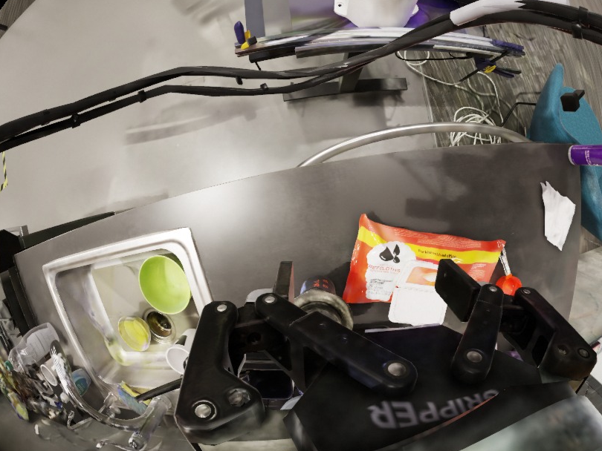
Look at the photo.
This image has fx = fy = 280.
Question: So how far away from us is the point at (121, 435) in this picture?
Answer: 560mm

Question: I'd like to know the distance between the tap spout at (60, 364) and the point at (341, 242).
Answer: 663mm

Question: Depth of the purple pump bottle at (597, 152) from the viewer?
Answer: 310mm

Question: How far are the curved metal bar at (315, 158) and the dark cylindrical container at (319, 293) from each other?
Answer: 275mm

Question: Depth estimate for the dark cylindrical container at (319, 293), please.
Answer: 373mm

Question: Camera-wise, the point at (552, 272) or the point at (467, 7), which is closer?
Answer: the point at (467, 7)

